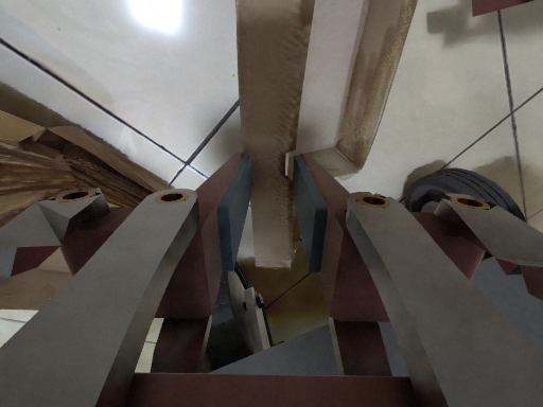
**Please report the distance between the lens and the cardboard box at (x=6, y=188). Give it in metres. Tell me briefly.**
Looks like 0.150 m.

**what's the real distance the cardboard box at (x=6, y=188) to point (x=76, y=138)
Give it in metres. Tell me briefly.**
Just about 0.090 m.

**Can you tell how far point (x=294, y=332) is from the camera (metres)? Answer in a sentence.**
Its depth is about 0.648 m.

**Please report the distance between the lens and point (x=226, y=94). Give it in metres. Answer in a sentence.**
Its depth is about 0.265 m.

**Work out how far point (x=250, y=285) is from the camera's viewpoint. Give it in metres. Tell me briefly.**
Maybe 0.478 m.

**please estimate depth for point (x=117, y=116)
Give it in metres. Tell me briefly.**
Looks like 0.250 m.

